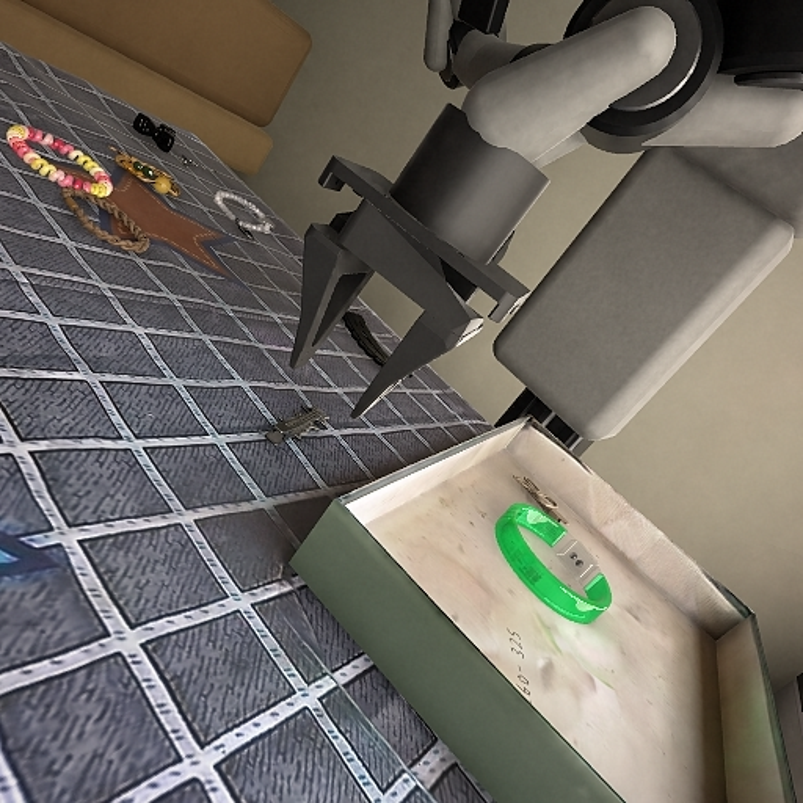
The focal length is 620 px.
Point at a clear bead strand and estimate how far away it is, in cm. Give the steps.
Pixel: (248, 226)
Edge pixels: (217, 191), (263, 233)
Span in the image = √((263 − 217)² + (233 − 191)²) = 62 px
True span ≈ 6.1 cm
Distance = focal length × true span / span in the image = 620 × 6.1 / 62 = 61.0 cm
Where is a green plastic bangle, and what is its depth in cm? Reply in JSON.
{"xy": [581, 607], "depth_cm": 33.1}
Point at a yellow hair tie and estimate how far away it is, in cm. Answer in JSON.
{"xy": [140, 170], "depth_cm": 48.4}
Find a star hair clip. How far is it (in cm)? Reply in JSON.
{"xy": [306, 422], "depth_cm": 33.4}
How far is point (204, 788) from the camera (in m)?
0.159
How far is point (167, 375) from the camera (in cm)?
30.0
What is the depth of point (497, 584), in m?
0.322
